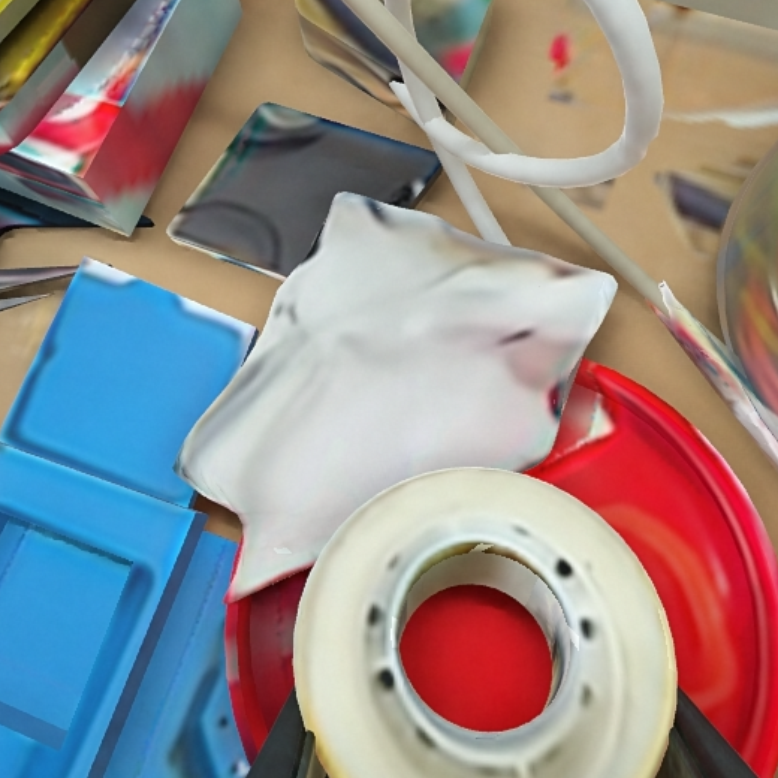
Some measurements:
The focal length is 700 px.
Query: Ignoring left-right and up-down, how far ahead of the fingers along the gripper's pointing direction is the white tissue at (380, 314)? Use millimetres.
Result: 51 mm.
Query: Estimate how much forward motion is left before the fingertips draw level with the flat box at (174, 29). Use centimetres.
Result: 9.6 cm.
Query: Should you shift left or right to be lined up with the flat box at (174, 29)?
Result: Left.
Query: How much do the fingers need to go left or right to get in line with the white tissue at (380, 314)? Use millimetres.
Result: 16 mm left.
